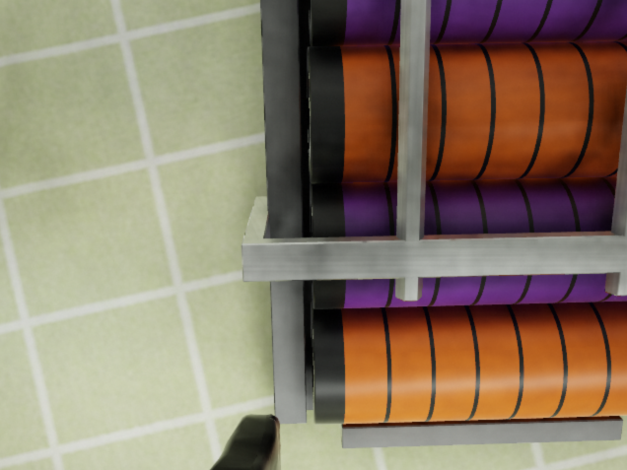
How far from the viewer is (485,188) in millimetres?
141

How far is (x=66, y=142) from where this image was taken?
0.19 meters

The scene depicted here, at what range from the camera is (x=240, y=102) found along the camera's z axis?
0.19 meters

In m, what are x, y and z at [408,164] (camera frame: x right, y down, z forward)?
(0.018, -0.014, 0.121)

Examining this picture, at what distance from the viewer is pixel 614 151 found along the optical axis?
132 mm

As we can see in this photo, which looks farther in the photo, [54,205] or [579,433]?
[54,205]

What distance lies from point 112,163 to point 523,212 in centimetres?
12.1

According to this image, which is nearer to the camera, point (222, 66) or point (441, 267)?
point (441, 267)

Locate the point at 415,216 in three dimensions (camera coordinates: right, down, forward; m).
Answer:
(0.020, -0.004, 0.124)

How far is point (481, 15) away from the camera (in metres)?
0.13

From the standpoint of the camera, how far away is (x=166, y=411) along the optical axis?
0.19 meters

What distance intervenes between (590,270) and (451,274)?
2.8 centimetres

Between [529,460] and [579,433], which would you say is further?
[529,460]

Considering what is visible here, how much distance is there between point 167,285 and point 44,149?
55 millimetres

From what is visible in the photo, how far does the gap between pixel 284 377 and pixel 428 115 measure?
78 mm

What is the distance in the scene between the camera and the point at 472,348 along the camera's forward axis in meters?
0.14

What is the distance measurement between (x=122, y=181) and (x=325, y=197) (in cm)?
8.1

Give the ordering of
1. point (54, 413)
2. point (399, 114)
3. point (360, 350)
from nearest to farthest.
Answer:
1. point (399, 114)
2. point (360, 350)
3. point (54, 413)

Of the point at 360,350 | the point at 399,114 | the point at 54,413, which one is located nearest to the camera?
the point at 399,114

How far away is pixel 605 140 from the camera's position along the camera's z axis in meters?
0.13

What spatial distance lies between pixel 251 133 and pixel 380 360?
0.09m

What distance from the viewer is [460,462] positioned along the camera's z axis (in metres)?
0.19

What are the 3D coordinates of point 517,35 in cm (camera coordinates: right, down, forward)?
(4.3, -4.2, 13.2)
